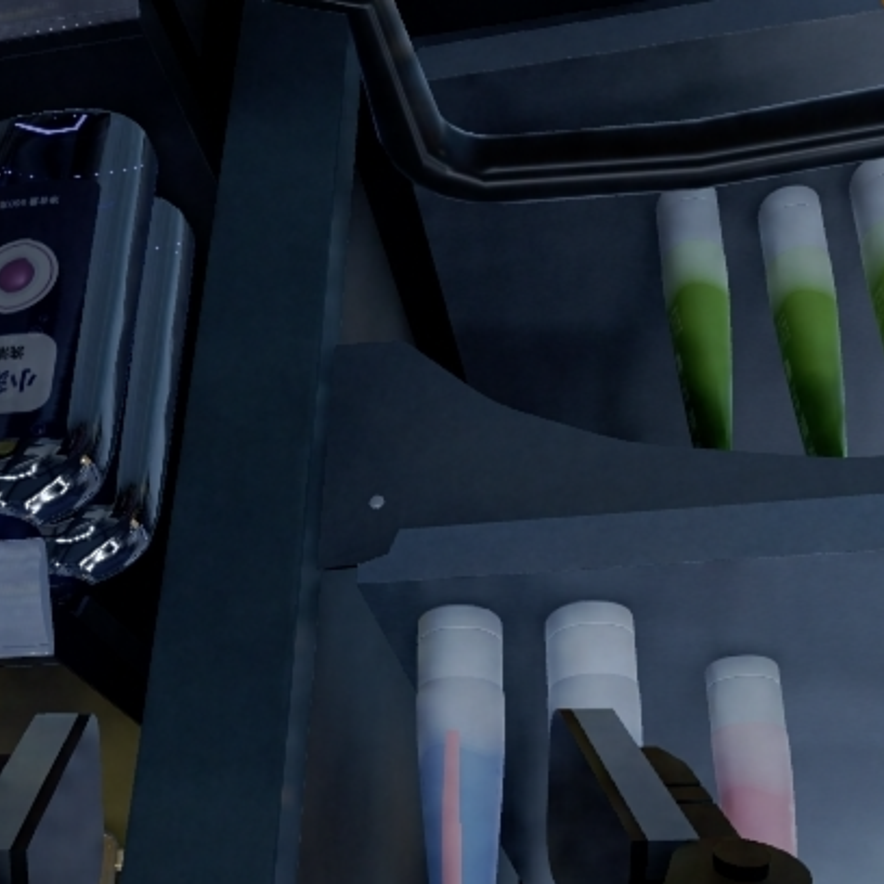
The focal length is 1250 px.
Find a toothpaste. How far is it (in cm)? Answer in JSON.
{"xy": [473, 657], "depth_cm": 47.7}
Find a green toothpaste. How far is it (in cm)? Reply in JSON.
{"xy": [798, 300], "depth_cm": 61.3}
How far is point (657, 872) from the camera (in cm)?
11.9
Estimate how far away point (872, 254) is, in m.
0.61
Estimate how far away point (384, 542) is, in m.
0.48
